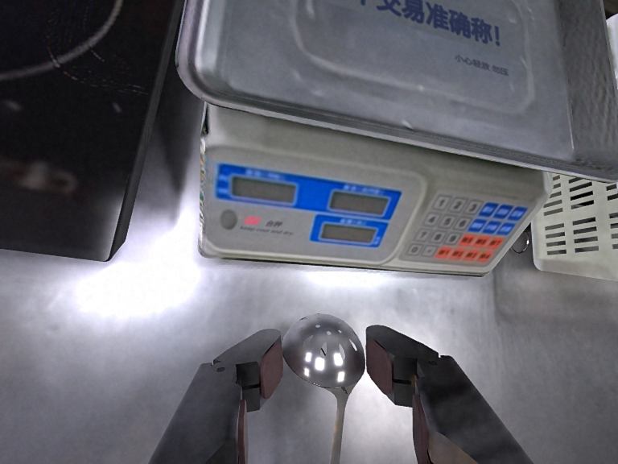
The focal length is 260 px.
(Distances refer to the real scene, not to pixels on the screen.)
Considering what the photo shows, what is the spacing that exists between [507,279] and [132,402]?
0.44 metres

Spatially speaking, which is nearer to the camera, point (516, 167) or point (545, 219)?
point (516, 167)

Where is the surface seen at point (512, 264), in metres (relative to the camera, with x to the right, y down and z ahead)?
(0.275, 0.044, 0.353)

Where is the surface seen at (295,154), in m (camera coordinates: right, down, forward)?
(-0.010, -0.058, 0.196)

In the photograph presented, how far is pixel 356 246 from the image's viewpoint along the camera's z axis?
0.843 ft

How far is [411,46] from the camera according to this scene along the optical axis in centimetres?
20.6

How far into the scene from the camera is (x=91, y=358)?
0.23 meters

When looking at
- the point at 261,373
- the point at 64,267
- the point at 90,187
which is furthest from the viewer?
the point at 64,267

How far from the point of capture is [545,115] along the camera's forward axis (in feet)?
0.75

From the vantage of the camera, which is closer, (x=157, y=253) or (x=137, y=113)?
(x=137, y=113)

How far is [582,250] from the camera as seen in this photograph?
1.008ft

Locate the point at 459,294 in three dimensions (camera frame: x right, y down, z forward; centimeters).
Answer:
(18.7, 7.8, 32.6)

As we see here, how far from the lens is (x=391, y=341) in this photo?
0.19 m

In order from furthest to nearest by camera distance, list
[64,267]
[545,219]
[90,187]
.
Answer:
[545,219] → [64,267] → [90,187]

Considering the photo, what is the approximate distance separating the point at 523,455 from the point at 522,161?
17.2cm

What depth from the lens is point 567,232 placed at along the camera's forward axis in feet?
1.05

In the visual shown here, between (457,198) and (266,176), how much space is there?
6.81 inches

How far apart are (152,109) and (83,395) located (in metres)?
0.26

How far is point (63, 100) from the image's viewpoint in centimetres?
20.0

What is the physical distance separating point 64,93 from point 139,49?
0.07 metres

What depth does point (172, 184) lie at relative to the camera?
269 mm

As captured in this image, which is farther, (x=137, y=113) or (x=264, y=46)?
(x=137, y=113)
